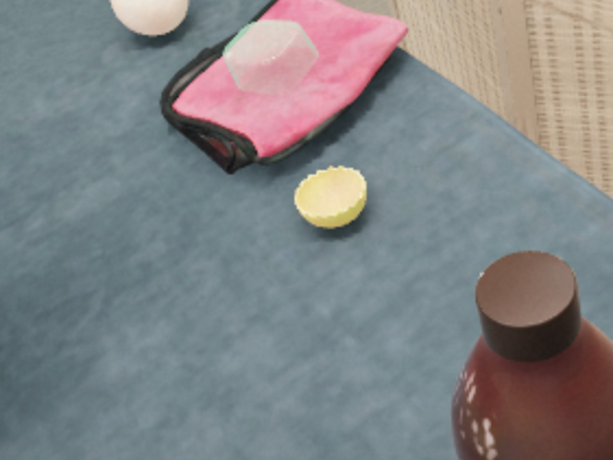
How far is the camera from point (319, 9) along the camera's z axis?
0.755m

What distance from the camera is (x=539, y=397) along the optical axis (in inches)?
10.48

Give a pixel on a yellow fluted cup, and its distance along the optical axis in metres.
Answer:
(323, 203), 0.620 metres

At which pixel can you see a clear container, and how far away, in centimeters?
(271,55), 66.4 centimeters

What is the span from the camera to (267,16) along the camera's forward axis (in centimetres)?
77.0

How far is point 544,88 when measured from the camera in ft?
4.212

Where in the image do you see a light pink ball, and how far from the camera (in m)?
(147,7), 0.801 m

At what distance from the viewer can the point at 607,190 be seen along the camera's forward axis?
54.14 inches

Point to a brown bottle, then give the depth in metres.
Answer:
[559, 417], 0.267 metres

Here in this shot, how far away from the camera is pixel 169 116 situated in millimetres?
719
